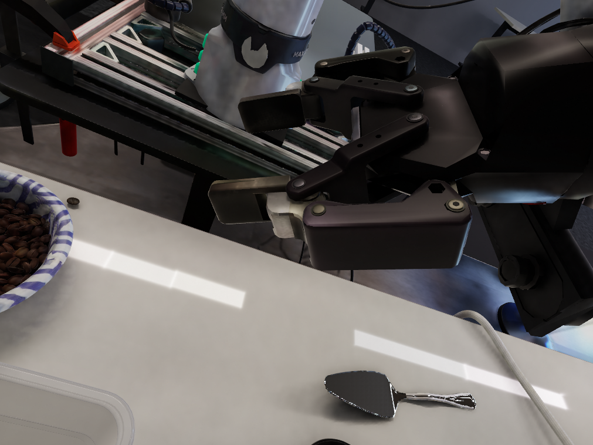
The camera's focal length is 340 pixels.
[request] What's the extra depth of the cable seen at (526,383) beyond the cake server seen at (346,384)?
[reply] approximately 114 mm
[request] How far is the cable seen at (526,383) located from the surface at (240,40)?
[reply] approximately 585 mm
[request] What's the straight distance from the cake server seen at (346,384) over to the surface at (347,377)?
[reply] approximately 7 mm
